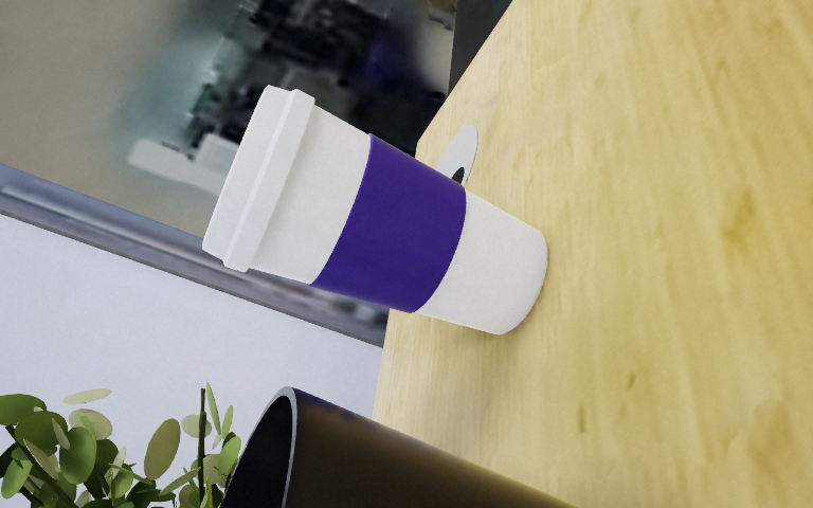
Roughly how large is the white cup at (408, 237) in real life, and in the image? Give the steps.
True size ≈ 14.0 cm
Edges: (284, 187), (539, 290)
Size in the image = sqrt((539 - 284)^2 + (290 - 187)^2) = 275 px
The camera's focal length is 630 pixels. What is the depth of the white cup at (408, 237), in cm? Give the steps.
Depth = focal length * true size / size in the image = 630 * 14.0 / 275 = 32.1 cm
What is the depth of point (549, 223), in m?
0.348
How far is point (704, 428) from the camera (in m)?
0.200
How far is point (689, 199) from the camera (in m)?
0.247
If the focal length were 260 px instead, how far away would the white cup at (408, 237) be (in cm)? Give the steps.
Depth = focal length * true size / size in the image = 260 * 14.0 / 275 = 13.2 cm
